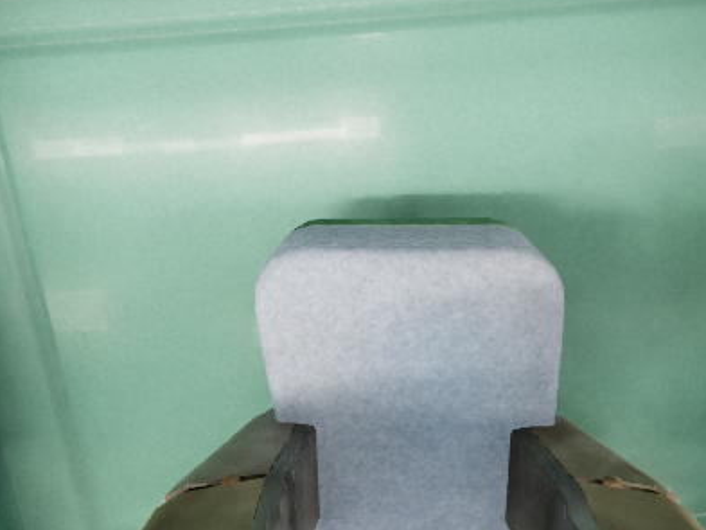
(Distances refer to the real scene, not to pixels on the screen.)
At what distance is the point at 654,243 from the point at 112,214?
18.5cm

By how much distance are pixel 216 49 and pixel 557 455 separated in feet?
0.469

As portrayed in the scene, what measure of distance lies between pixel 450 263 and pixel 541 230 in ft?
0.242

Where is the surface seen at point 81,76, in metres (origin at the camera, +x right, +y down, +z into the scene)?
(-0.085, -0.061, 0.147)

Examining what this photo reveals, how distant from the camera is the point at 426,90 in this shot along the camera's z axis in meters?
0.138

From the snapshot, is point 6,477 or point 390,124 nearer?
point 390,124

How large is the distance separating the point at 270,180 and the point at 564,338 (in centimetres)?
11.7

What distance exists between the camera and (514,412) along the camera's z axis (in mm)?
100

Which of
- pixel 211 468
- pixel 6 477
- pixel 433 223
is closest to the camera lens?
pixel 211 468

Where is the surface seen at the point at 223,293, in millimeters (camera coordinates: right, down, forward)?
(-44, 9, 167)

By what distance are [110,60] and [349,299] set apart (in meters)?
0.116

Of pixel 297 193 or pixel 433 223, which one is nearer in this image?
pixel 433 223

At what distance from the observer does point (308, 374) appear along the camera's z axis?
10.2 cm

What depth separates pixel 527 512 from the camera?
0.095 metres

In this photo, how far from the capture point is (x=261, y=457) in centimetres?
9.2

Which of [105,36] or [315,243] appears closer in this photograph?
[315,243]

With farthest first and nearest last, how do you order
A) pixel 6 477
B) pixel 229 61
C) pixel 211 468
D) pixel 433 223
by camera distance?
pixel 6 477 > pixel 229 61 > pixel 433 223 > pixel 211 468

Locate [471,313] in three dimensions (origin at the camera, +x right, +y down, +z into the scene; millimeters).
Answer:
(25, 10, 94)

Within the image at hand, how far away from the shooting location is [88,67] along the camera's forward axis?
0.479 feet

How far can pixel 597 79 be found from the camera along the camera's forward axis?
13.1cm

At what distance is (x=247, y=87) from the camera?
14.3 centimetres

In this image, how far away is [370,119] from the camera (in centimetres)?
14.2

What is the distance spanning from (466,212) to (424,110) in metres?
0.037
